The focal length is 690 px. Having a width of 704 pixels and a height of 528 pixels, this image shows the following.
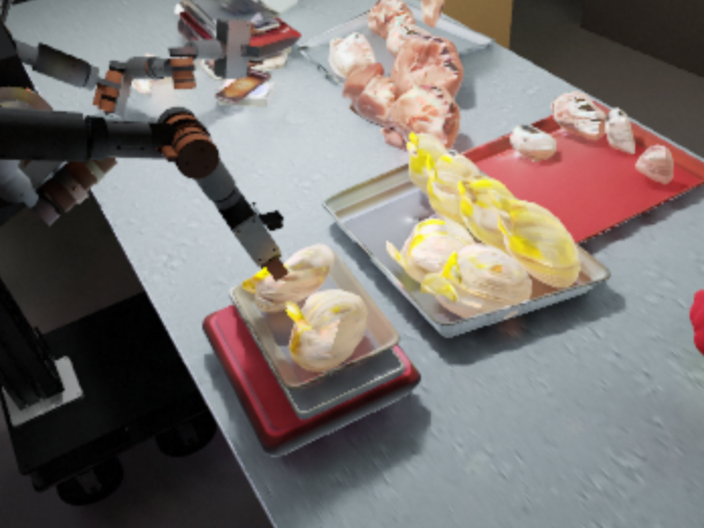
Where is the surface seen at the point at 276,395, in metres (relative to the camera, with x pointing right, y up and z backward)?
(-0.126, -0.220, -1.126)

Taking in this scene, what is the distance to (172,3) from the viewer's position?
2.621m

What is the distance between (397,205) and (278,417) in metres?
0.682

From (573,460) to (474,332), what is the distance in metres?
0.312

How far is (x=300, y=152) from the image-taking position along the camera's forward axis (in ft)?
5.947

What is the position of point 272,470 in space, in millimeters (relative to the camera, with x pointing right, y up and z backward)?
(-133, -344, -1117)

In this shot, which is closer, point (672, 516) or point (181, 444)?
point (672, 516)

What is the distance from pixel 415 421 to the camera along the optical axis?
1.164 metres

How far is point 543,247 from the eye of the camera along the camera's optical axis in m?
1.285

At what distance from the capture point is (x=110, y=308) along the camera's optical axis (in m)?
2.124

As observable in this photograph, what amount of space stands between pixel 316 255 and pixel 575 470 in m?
0.548

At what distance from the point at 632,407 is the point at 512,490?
0.267 m

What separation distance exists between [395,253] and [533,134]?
0.521 metres

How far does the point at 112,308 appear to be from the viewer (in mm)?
2124

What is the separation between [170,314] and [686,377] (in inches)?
38.86

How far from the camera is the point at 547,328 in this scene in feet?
4.249

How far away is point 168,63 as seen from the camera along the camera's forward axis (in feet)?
5.734

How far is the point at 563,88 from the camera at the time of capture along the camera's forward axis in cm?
193.8

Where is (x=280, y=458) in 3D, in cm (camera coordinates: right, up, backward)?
(-12.1, -32.8, -113.3)
